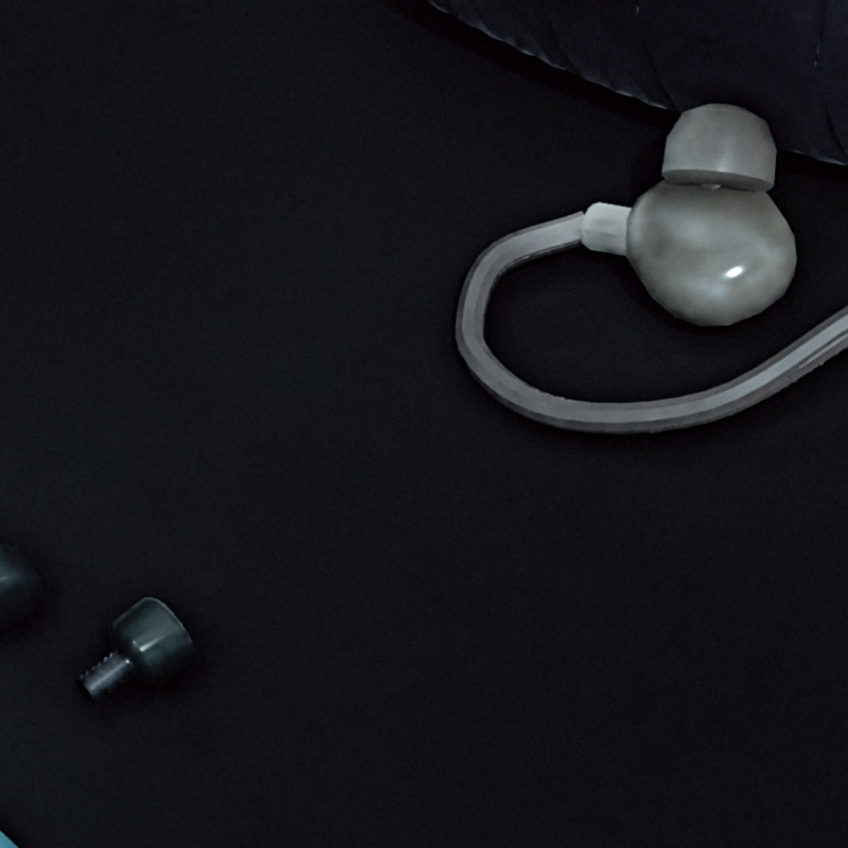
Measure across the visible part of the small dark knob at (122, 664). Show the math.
Actual size: about 1.2 cm
Opposite edges: (83, 694), (179, 621)
Size in the image = sqrt((179 - 83)^2 + (694 - 621)^2) = 121 px
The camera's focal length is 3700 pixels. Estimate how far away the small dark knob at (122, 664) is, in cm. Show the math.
Depth = focal length * actual size / size in the image = 3700 * 1.2 / 121 = 36.7 cm
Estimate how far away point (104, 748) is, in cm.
38.7
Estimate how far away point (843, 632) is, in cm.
38.1
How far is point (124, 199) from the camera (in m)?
0.442
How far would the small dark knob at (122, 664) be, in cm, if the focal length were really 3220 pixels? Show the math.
Depth = focal length * actual size / size in the image = 3220 * 1.2 / 121 = 31.9 cm
